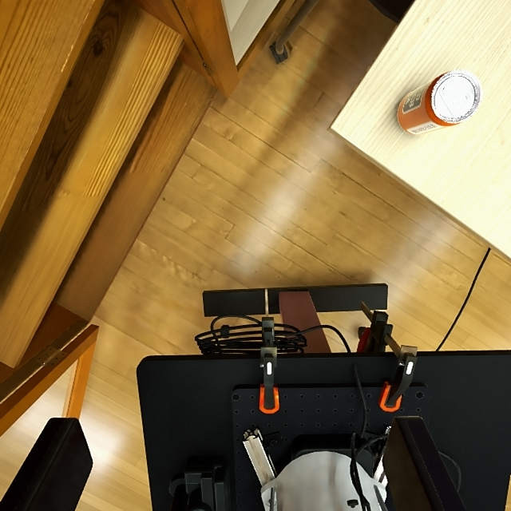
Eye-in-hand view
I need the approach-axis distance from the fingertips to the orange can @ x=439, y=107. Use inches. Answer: In the gripper's forward direction, the gap from the tips to the orange can @ x=439, y=107 measures 13.4 in.
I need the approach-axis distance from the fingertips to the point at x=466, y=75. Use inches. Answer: In the gripper's forward direction, the gap from the tips to the point at x=466, y=75 measures 13.8 in.
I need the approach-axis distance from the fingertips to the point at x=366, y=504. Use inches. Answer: In the gripper's forward direction, the gap from the tips to the point at x=366, y=504 measures 5.8 in.
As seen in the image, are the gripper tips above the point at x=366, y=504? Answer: Yes.
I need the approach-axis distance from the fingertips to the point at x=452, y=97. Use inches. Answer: In the gripper's forward direction, the gap from the tips to the point at x=452, y=97 measures 13.5 in.
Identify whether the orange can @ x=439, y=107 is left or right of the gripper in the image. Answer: The orange can @ x=439, y=107 is positioned to the gripper's right.
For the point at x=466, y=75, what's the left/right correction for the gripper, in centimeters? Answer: Compared with the fingertips, the point at x=466, y=75 sits off to the side by 23.3 cm to the right.
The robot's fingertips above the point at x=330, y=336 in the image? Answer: No.
